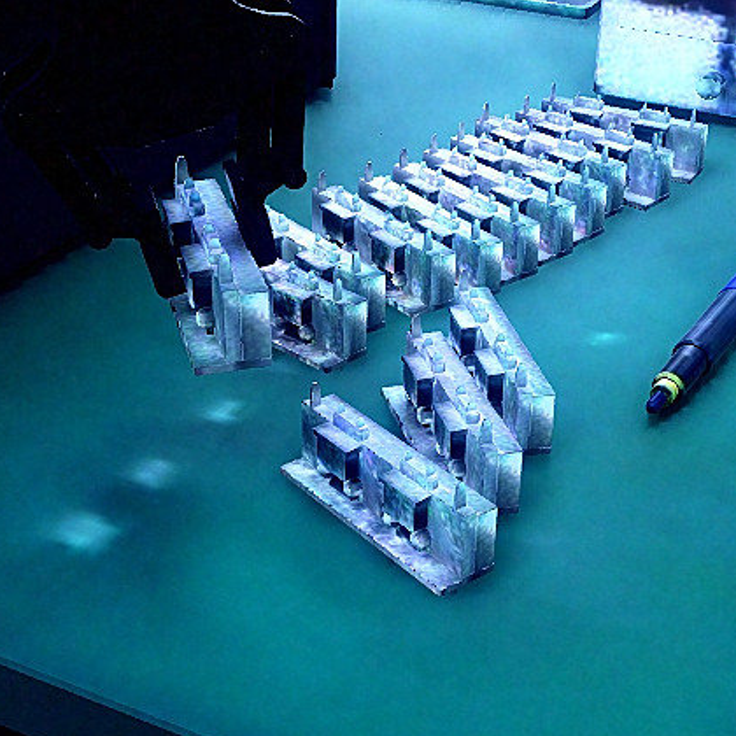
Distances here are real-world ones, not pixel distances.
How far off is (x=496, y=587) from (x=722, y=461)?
116mm

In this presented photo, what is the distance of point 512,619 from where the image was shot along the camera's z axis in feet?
1.581

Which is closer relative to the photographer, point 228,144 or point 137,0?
point 137,0

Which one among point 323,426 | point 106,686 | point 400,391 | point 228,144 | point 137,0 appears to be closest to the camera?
point 137,0

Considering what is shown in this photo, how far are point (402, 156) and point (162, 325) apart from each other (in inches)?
6.03

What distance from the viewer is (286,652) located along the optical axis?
1.531ft

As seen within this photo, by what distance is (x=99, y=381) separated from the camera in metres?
0.604

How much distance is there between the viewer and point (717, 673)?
46.1cm

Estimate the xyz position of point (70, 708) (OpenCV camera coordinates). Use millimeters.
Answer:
(-87, 100, 456)

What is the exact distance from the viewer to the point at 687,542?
518mm

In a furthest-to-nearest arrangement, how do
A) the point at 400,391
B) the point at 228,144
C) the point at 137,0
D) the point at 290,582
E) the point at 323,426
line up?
1. the point at 228,144
2. the point at 400,391
3. the point at 323,426
4. the point at 290,582
5. the point at 137,0

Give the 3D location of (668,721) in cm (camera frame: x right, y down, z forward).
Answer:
(8.6, 10.1, 44.3)

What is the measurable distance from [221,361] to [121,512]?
3.79 inches

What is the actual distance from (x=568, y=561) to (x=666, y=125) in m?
0.347

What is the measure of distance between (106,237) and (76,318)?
0.198 metres

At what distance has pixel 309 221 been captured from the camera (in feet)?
2.422

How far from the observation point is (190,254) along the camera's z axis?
468 millimetres

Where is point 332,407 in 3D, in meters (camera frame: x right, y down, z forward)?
(-0.013, 0.014, 0.542)

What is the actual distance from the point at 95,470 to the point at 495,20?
0.575 metres

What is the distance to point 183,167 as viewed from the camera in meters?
0.511

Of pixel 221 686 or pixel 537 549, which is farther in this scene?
pixel 537 549

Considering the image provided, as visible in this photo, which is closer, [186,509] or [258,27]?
[258,27]

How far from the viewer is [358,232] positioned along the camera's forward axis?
0.684 m
